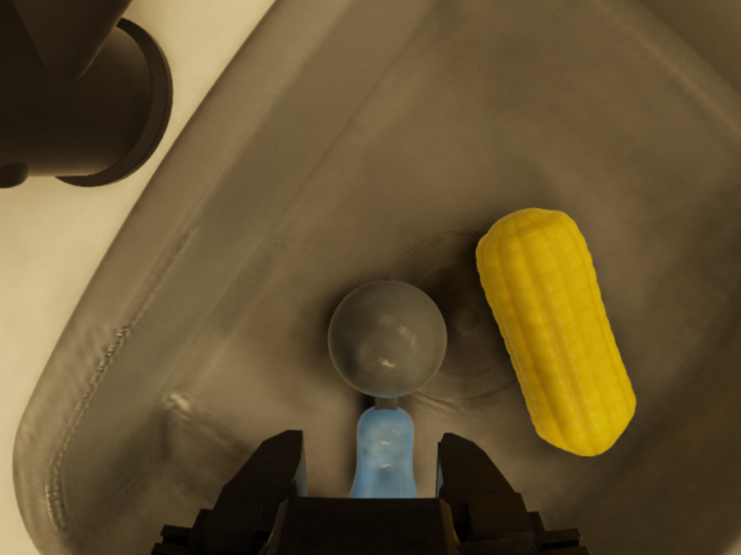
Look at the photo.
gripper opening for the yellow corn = 3.0 centimetres.
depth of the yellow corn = 14.0 centimetres.
